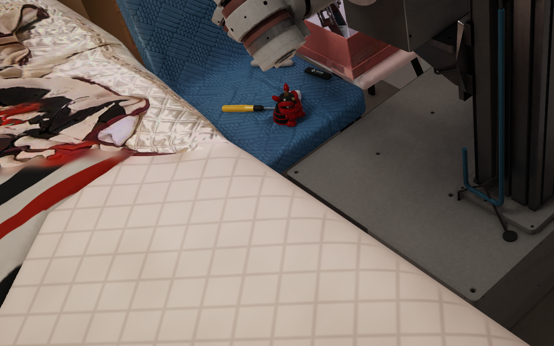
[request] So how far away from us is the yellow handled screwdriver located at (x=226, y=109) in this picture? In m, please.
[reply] 1.77
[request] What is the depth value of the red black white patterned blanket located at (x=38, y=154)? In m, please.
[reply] 1.49
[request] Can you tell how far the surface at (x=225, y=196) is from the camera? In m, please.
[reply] 1.28
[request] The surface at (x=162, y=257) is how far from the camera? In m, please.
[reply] 1.20
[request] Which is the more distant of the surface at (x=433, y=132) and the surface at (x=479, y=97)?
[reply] surface at (x=433, y=132)
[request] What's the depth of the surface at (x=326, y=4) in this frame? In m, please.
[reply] 1.13
